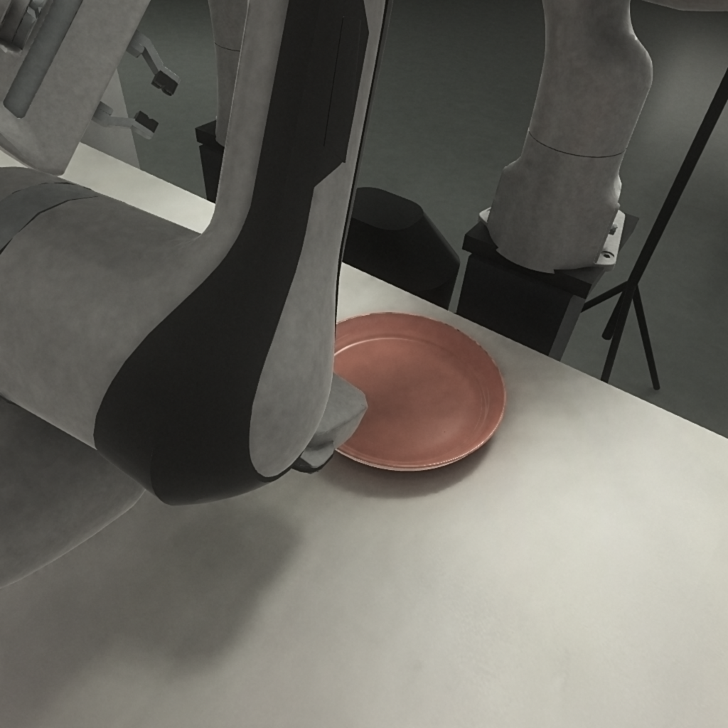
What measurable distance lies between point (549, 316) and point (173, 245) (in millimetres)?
597

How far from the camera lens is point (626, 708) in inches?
14.25

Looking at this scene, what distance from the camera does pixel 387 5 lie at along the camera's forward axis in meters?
0.21

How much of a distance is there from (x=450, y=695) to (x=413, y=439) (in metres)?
0.20

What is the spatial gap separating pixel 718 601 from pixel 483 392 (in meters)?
0.24

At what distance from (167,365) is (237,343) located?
0.072 ft

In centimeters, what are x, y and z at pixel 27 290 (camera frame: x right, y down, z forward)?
(-11.5, -2.5, 19.1)

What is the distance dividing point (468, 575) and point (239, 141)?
1.155 ft

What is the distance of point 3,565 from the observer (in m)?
0.23

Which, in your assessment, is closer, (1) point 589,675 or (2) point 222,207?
(2) point 222,207

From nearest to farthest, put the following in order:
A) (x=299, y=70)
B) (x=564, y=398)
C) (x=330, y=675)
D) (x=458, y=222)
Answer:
(x=299, y=70) → (x=330, y=675) → (x=564, y=398) → (x=458, y=222)

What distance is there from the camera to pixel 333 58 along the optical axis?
181 millimetres

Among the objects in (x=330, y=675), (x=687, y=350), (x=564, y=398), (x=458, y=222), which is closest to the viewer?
(x=330, y=675)

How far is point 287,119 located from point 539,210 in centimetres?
53.9

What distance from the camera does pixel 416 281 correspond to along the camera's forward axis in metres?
0.80

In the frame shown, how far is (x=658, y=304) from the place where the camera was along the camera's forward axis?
6.385 ft

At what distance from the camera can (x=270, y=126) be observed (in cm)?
17.7

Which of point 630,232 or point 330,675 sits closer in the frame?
point 330,675

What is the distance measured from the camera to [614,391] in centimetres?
56.8

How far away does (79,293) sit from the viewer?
7.36 inches

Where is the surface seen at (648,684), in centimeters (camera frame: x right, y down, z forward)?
(18.9, 21.3, 37.3)

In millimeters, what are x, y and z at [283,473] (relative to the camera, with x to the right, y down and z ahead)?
(-32, 43, 221)

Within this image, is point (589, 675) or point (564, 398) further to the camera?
point (564, 398)
